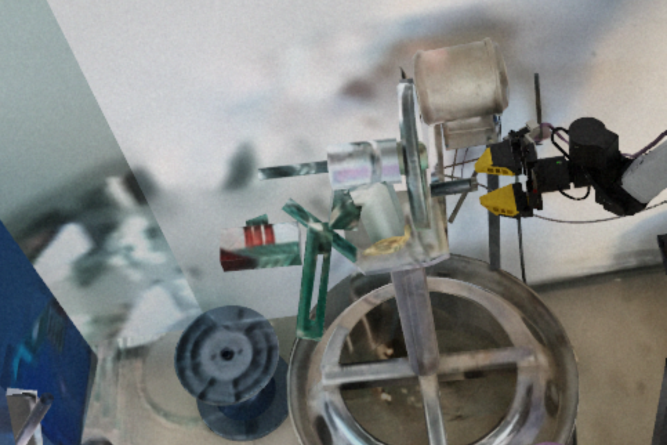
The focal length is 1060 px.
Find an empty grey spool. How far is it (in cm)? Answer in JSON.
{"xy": [231, 344], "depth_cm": 258.1}
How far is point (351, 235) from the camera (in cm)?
189.5
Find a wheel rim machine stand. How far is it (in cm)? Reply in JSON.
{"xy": [403, 281], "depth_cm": 196.9}
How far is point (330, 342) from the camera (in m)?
2.416
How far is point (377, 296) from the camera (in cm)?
245.4
